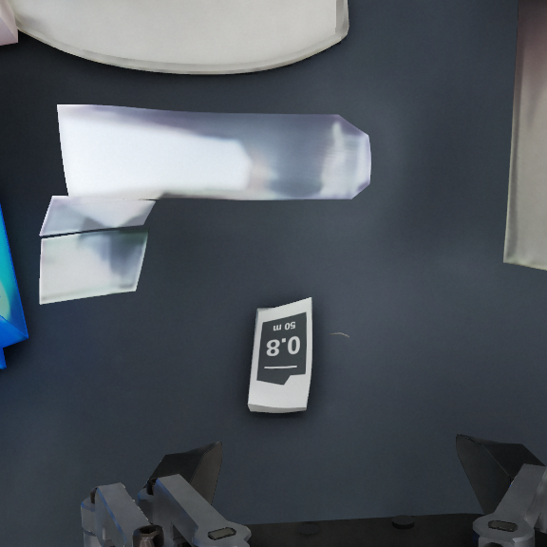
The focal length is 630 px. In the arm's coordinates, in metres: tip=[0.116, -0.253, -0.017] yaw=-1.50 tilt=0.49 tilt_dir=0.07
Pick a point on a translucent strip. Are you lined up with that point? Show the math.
Translucent strip: at (543, 98)
Spot straight below the gripper: (334, 474)
Error right in the image ≈ 0.142 m
Error up in the image ≈ 0.220 m
Image right, in the arm's axes = (cos(yaw), sin(yaw)) = (cos(-1.50), sin(-1.50)) = (0.071, -0.997)
Image up, in the arm's axes = (-sin(yaw), cos(yaw)) = (0.997, 0.071)
Move = error right × image right + error up × image up = 0.142 × (0.071, -0.997) + 0.220 × (0.997, 0.071) = (0.229, -0.126) m
Goal = tip + move = (0.116, -0.253) + (0.229, -0.126) = (0.345, -0.379) m
Distance to move = √(0.229² + (-0.126)²) = 0.261 m
Lined up (within 0.02 m)? 0.261 ≥ 0.02, so no
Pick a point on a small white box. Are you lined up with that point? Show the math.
Small white box: at (279, 349)
Spot straight below the gripper: (334, 474)
Error right in the image ≈ -0.024 m
Error up in the image ≈ 0.059 m
Image right, in the arm's axes = (cos(yaw), sin(yaw)) = (cos(-1.50), sin(-1.50)) = (0.071, -0.997)
Image up, in the arm's axes = (-sin(yaw), cos(yaw)) = (0.997, 0.071)
Move = error right × image right + error up × image up = -0.024 × (0.071, -0.997) + 0.059 × (0.997, 0.071) = (0.057, 0.028) m
Goal = tip + move = (0.116, -0.253) + (0.057, 0.028) = (0.173, -0.225) m
Distance to move = √(0.057² + 0.028²) = 0.064 m
Lined up (within 0.02 m)? 0.064 ≥ 0.02, so no
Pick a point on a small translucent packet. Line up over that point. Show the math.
Small translucent packet: at (84, 267)
Spot straight below the gripper: (334, 474)
Error right in the image ≈ -0.132 m
Error up in the image ≈ 0.115 m
Image right, in the arm's axes = (cos(yaw), sin(yaw)) = (cos(-1.50), sin(-1.50)) = (0.071, -0.997)
Image up, in the arm's axes = (-sin(yaw), cos(yaw)) = (0.997, 0.071)
Move = error right × image right + error up × image up = -0.132 × (0.071, -0.997) + 0.115 × (0.997, 0.071) = (0.105, 0.140) m
Goal = tip + move = (0.116, -0.253) + (0.105, 0.140) = (0.221, -0.113) m
Distance to move = √(0.105² + 0.140²) = 0.175 m
Lined up already (within 0.02 m)? 0.175 ≥ 0.02, so no
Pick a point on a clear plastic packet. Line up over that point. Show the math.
Clear plastic packet: at (221, 157)
Spot straight below the gripper: (334, 474)
Error right in the image ≈ -0.058 m
Error up in the image ≈ 0.186 m
Image right, in the arm's axes = (cos(yaw), sin(yaw)) = (cos(-1.50), sin(-1.50)) = (0.071, -0.997)
Image up, in the arm's axes = (-sin(yaw), cos(yaw)) = (0.997, 0.071)
Move = error right × image right + error up × image up = -0.058 × (0.071, -0.997) + 0.186 × (0.997, 0.071) = (0.181, 0.071) m
Goal = tip + move = (0.116, -0.253) + (0.181, 0.071) = (0.297, -0.182) m
Distance to move = √(0.181² + 0.071²) = 0.194 m
Lined up already (within 0.02 m)? 0.194 ≥ 0.02, so no
